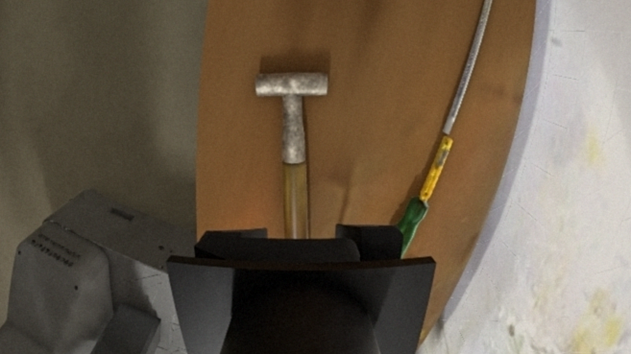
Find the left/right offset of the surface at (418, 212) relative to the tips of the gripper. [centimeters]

Right by 12 centimeters

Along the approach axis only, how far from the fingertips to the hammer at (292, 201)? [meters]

Around 0.08 meters

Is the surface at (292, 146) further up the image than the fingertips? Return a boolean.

True

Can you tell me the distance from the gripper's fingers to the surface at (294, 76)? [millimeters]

Around 131 millimeters

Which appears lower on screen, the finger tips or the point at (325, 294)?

The point at (325, 294)

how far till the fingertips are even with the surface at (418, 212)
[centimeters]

Around 8 centimeters

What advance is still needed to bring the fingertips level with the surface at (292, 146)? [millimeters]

Around 72 millimeters

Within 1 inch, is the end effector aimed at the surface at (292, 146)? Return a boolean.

False

